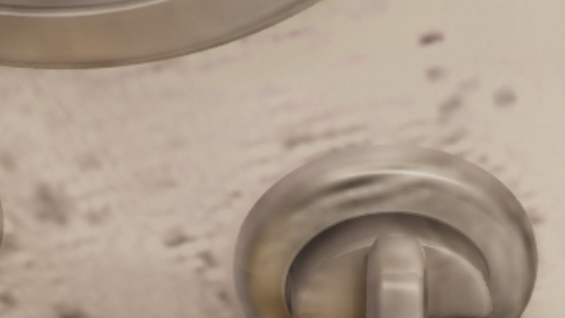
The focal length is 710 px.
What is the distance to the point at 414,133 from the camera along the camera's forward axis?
4.47 inches

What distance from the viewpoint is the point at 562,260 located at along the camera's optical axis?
127 millimetres

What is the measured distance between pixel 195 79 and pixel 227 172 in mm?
18

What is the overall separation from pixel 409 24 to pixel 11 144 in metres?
0.067

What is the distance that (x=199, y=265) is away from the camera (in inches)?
5.18

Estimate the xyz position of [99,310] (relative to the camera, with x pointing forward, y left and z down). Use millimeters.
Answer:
(139, 35, 29)

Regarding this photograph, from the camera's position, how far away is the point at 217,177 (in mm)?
120

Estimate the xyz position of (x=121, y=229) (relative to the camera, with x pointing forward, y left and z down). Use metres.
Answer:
(0.128, 0.028, 0.012)

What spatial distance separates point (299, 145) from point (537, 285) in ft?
0.176

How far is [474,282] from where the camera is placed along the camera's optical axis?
11.6 centimetres

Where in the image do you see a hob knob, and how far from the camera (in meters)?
(414,273), 0.108 meters

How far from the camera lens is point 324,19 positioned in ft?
0.339

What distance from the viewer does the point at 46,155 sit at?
0.120 m

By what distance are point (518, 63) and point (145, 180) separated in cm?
6.3

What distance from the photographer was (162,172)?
4.74 inches
